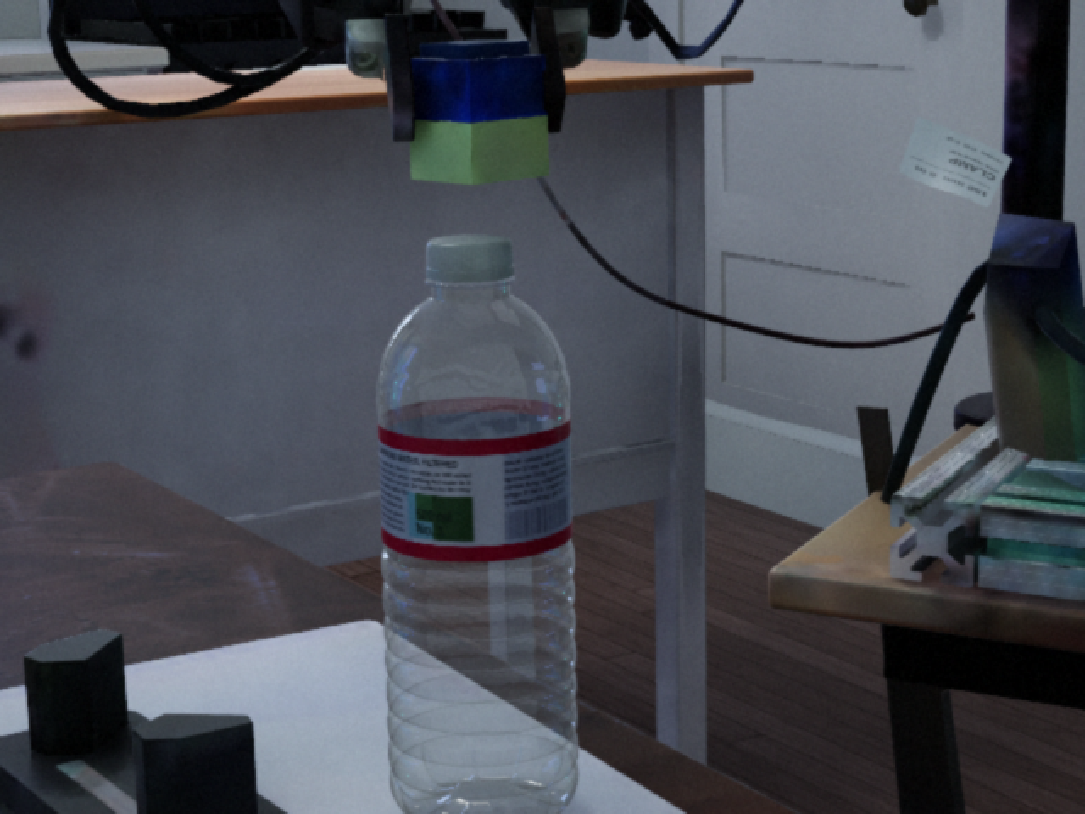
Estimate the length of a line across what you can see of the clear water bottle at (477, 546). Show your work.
Physical span ≈ 6.1 cm
Endpoints: (385, 548), (572, 544)
Apparent span = √((572 - 385)² + (548 - 544)²) = 187 px
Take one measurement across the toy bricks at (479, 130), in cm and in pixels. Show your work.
Physical span ≈ 4.5 cm
Endpoints: (479, 39), (479, 184)
Apparent span = 184 - 39 = 145 px
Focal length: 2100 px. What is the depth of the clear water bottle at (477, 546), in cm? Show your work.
Depth = focal length · physical span / apparent span = 2100 · 6.1 / 187 = 68.5 cm
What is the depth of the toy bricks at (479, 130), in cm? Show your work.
Depth = focal length · physical span / apparent span = 2100 · 4.5 / 145 = 65.2 cm
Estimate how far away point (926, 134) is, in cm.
101.9
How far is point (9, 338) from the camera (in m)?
2.014
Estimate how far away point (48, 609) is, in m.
0.964
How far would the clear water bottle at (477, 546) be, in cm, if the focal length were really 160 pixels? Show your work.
Depth = focal length · physical span / apparent span = 160 · 6.1 / 187 = 5.2 cm
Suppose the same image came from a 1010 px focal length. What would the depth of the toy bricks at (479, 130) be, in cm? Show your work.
Depth = focal length · physical span / apparent span = 1010 · 4.5 / 145 = 31.3 cm
